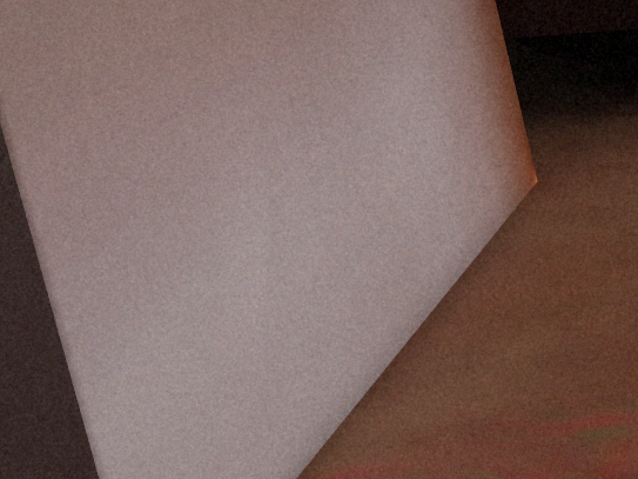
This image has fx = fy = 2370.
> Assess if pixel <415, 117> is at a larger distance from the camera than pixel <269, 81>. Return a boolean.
True
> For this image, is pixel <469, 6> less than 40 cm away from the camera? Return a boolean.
False
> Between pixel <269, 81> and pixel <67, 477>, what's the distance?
14.0 cm
